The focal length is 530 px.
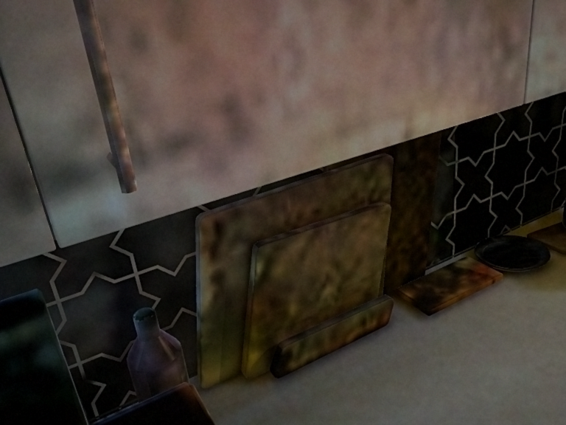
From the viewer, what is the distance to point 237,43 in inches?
14.96

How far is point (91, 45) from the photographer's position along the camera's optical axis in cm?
30.1

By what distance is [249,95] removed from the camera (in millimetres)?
398

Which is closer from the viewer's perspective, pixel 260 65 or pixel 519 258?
pixel 260 65

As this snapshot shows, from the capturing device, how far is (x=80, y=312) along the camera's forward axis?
73.1cm

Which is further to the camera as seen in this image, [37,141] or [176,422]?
[176,422]

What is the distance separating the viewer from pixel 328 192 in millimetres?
829

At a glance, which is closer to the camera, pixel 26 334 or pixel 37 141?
pixel 37 141

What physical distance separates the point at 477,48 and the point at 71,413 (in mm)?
549

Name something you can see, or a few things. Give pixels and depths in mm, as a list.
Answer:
- mottled brown board stand [371,322]: 906 mm
- black round dish [522,251]: 1094 mm
- flat board [424,295]: 979 mm
- purplish container [149,372]: 697 mm

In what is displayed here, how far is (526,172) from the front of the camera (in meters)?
1.147

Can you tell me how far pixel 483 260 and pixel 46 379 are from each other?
0.838 metres

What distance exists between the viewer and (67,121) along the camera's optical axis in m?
0.339

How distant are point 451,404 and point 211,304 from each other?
37.7 centimetres

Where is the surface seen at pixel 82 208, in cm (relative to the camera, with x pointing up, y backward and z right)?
(0.3, -36.2, -13.8)

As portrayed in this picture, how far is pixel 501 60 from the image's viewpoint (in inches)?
20.66

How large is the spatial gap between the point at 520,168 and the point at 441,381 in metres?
0.552

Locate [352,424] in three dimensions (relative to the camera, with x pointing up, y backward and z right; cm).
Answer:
(-30.0, -74.4, 9.8)
